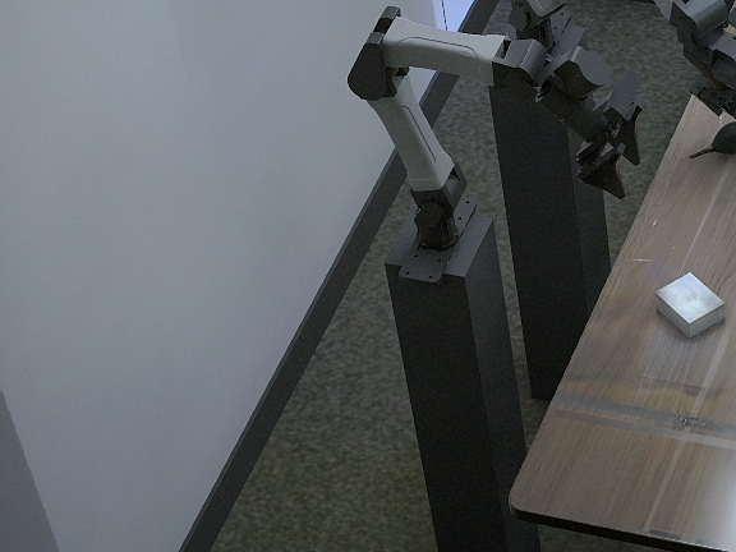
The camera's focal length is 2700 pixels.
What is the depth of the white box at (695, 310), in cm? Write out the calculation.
Actual size ≈ 9.9 cm
Endpoints: (667, 285), (712, 325)
Size in pixels = √((712 - 667)² + (325 - 285)²) = 60 px
Distance from the camera = focal length · actual size / size in pixels = 2700 · 9.9 / 60 = 445.5 cm
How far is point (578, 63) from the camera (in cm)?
402.2
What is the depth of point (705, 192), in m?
4.448
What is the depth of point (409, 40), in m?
4.107
